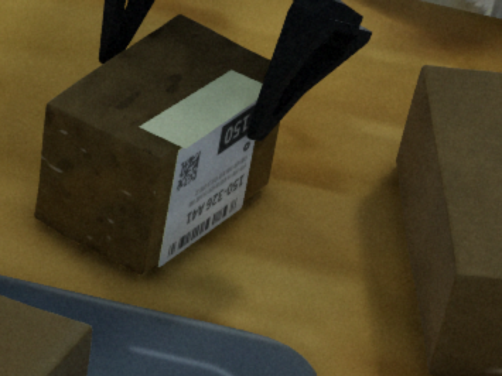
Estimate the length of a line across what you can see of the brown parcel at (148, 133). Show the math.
Real size ≈ 10.3 cm
Endpoints: (100, 66), (216, 226)
Size in pixels = √((216 - 100)² + (226 - 66)²) = 198 px
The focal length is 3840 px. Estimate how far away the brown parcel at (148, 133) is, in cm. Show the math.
Distance from the camera = focal length × real size / size in pixels = 3840 × 10.3 / 198 = 199.8 cm
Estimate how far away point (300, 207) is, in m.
2.000
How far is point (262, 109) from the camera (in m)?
1.918
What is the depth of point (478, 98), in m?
1.990
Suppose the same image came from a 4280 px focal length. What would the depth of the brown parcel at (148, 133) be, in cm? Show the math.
Distance from the camera = focal length × real size / size in pixels = 4280 × 10.3 / 198 = 222.6 cm
